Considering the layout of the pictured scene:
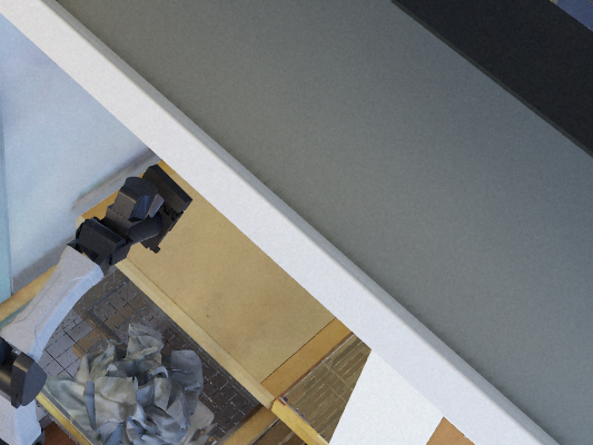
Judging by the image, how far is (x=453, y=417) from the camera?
1.234 m

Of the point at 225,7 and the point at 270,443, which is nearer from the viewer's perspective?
the point at 225,7

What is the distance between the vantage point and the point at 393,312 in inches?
47.67

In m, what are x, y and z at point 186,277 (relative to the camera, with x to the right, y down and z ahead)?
(-0.238, 0.119, 2.439)

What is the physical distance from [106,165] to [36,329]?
0.819 metres

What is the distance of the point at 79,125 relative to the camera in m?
2.318

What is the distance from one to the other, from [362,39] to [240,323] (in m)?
1.432

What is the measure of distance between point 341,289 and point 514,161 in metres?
0.335

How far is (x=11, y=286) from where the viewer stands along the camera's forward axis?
246.0 centimetres

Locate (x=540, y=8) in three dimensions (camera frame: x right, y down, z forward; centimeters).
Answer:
(21.4, -18.8, 99.6)

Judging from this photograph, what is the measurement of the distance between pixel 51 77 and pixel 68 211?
1.584ft

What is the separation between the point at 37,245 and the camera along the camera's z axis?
99.31 inches

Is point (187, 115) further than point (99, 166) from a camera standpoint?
No

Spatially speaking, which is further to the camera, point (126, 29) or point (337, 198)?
point (126, 29)

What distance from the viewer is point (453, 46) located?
3.123 ft

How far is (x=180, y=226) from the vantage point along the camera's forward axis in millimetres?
2515

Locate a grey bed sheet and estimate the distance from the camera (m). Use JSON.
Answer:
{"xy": [155, 403], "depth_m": 2.396}

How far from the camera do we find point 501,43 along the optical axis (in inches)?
37.85
